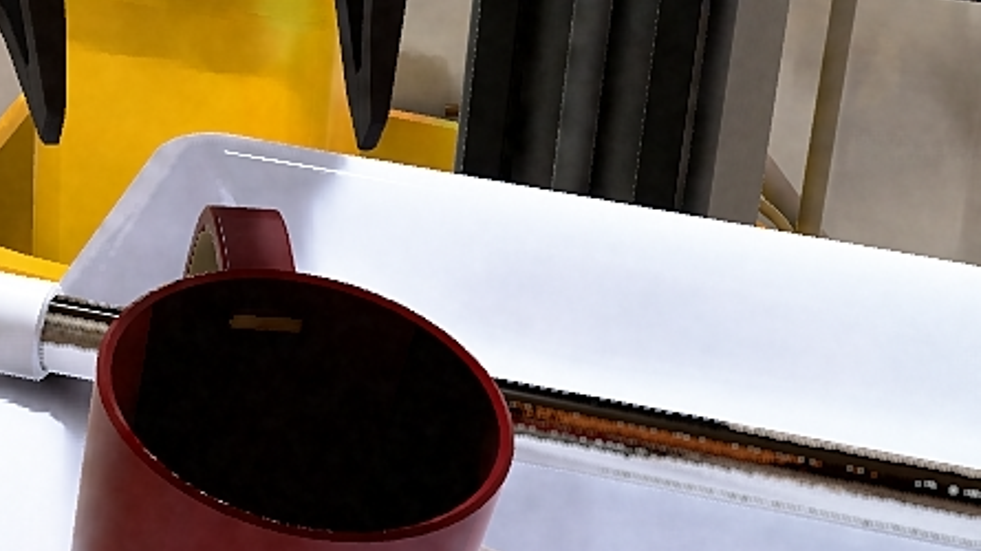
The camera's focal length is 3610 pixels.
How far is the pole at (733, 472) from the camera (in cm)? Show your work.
True size ≈ 1.9 cm
Opposite edges: (728, 504), (743, 425)
Size in the image = √((743 - 728)² + (504 - 425)²) = 80 px
Depth = focal length · true size / size in the image = 3610 · 1.9 / 80 = 85.7 cm
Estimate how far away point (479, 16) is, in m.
1.355
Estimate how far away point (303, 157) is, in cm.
102.0
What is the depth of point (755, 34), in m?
1.371
